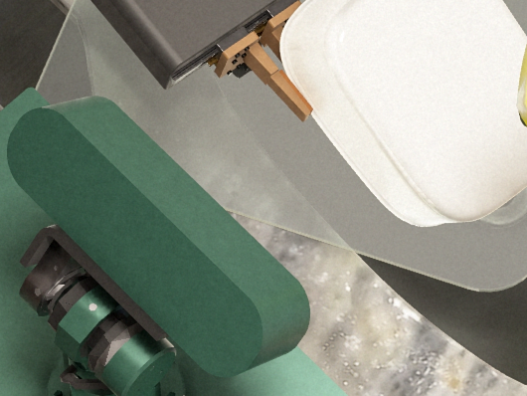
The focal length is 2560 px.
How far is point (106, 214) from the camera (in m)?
1.13
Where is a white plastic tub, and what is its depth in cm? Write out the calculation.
Pixel: (406, 89)
Opposite edges: (338, 150), (514, 17)
Size in the image = √((514 − 338)² + (150 − 17)²) = 221 px
Physical size ≈ 14.9 cm
Depth = focal length × physical size / size in the image = 2560 × 14.9 / 221 = 172.6 cm
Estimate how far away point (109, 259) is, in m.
1.13
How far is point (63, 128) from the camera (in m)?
1.13
